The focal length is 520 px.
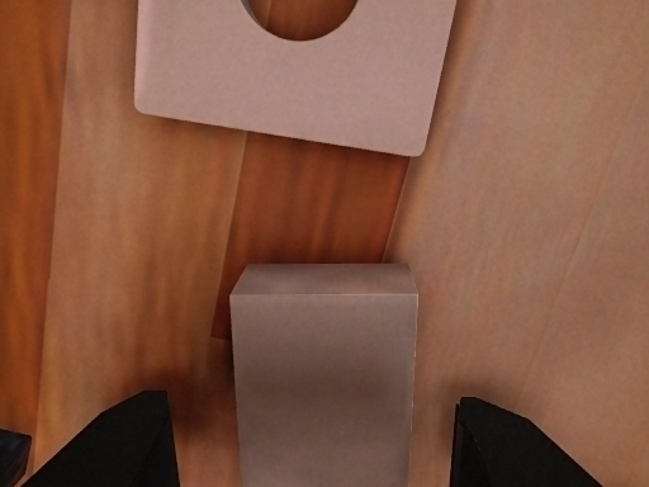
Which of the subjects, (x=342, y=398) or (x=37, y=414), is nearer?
(x=342, y=398)

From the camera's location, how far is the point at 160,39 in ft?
0.242

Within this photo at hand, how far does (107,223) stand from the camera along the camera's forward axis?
0.092 metres

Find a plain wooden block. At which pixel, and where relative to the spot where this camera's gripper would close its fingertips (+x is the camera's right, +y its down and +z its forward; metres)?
(342, 391), offset (0.004, -0.013, -0.007)

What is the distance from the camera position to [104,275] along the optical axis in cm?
9.5

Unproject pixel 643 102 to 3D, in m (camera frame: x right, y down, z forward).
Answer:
(0.052, -0.023, 0.085)

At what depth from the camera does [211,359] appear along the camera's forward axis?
0.328ft

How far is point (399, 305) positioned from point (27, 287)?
2.70 inches

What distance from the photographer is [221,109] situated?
7.7 cm

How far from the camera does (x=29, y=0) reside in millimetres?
82

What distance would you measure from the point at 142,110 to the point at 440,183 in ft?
0.162

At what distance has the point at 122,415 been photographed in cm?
8.2

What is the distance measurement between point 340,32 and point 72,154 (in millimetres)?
50

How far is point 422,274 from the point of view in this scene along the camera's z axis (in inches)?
3.72

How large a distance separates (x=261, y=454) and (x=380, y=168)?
0.052m

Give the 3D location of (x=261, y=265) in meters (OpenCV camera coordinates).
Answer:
(-0.011, 0.004, 0.092)
